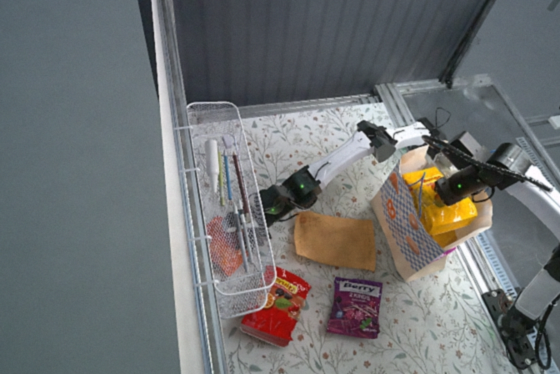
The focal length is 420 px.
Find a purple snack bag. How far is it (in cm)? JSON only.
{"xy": [349, 300], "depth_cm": 110.7}
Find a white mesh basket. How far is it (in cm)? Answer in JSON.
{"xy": [260, 289], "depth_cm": 65.6}
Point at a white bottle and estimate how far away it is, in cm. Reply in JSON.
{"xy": [210, 155], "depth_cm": 87.9}
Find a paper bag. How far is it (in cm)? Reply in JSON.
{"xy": [402, 224], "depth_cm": 108.5}
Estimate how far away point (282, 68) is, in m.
1.395
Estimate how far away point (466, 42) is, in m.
1.533
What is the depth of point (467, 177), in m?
0.922
